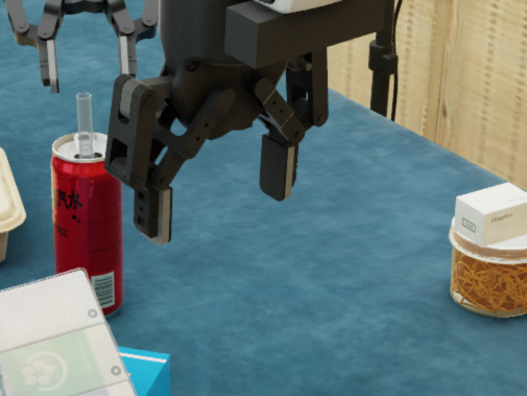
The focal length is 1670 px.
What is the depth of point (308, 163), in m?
1.655
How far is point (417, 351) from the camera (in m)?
1.338
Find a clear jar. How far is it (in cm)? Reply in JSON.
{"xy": [498, 299], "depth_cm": 137.8}
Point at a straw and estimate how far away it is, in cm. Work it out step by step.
Pixel: (81, 98)
Edges: (83, 93), (86, 158)
Size in the image = √((86 - 83)² + (158 - 93)²) = 65 px
True size ≈ 5.2 cm
Depth = focal length · true size / size in the image = 1670 · 5.2 / 65 = 133.6 cm
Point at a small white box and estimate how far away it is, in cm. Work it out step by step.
Pixel: (473, 209)
Edges: (484, 189), (499, 242)
Size in the image = √((499 - 484)² + (242 - 189)²) = 55 px
True size ≈ 4.7 cm
Depth = focal length · true size / size in the image = 1670 · 4.7 / 55 = 142.7 cm
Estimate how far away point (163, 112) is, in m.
0.946
